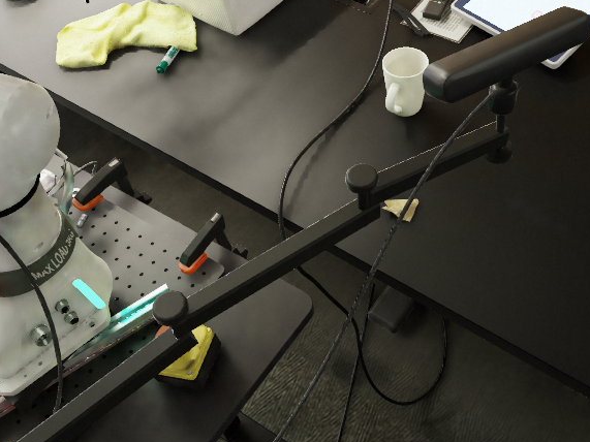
lens-to-yellow cloth near (99, 38) distance ... 1471 millimetres
the black cable near (281, 198) distance from lens ... 1160 millimetres
the white cup near (407, 73) camera range ... 1257 millimetres
est. distance the black cable near (281, 198) to the white cup near (407, 73) ... 344 millimetres
depth at pixel (248, 403) ... 1758 millimetres
pixel (444, 199) z-depth ... 1137 millimetres
camera depth of pixel (217, 378) ... 958 millimetres
